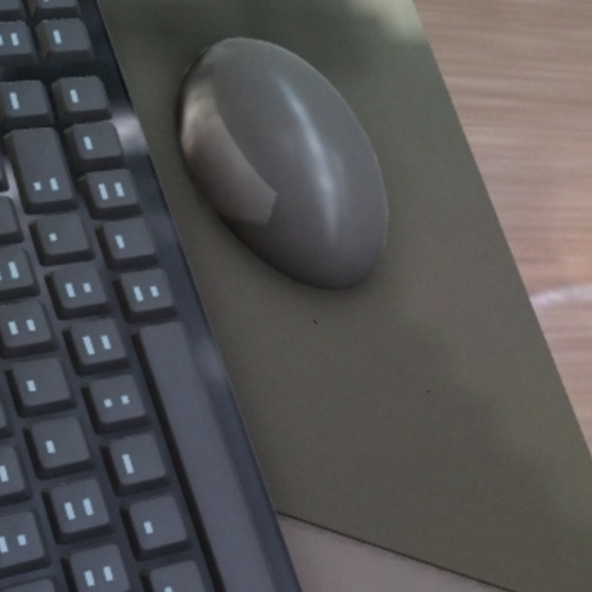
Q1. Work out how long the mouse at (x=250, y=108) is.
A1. Approx. 9.6 cm

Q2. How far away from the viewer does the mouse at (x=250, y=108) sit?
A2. Approx. 33.8 cm

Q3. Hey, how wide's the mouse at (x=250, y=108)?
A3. Approx. 5.6 cm

